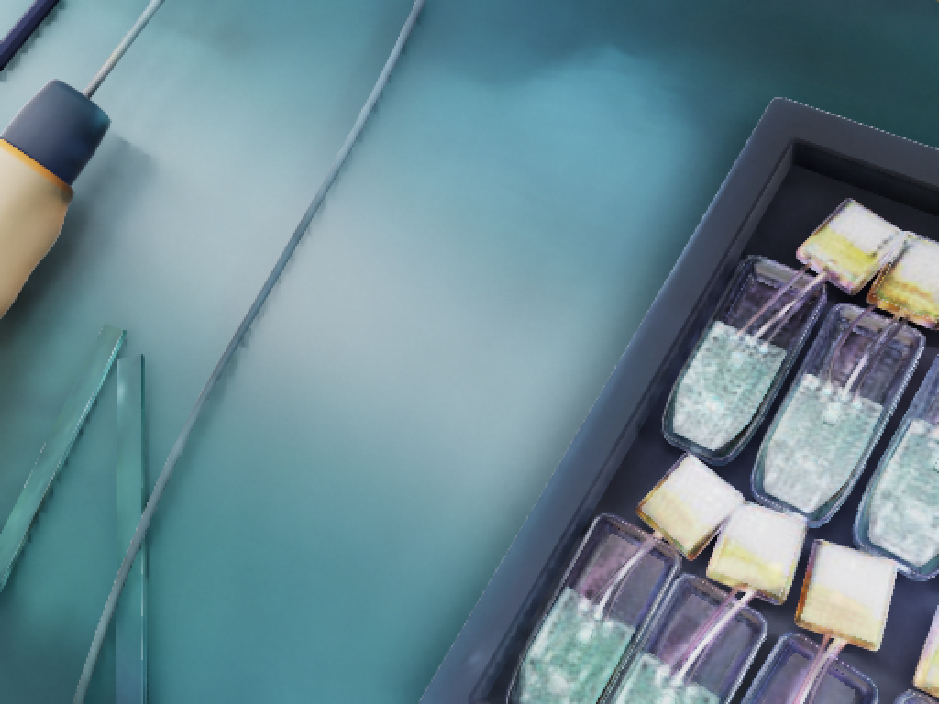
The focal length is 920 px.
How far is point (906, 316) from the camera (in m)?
0.190
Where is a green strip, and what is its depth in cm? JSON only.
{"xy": [15, 538], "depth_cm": 25.7}
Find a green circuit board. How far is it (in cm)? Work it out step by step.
Location: (719, 365)
Endpoints: (673, 445), (858, 203)
Size in pixels = sqrt((858 - 673)^2 + (445 - 203)^2) = 305 px
Real size ≈ 6.6 cm
Depth = focal length * real size / size in pixels = 920 * 6.6 / 305 = 19.9 cm
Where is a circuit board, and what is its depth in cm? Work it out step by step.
Location: (684, 668)
Endpoints: (668, 592), (760, 644)
Size in pixels = sqrt((760 - 668)^2 + (644 - 592)^2) = 106 px
Real size ≈ 2.0 cm
Depth = focal length * real size / size in pixels = 920 * 2.0 / 106 = 17.4 cm
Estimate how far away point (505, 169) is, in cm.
25.2
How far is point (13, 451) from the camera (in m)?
0.270
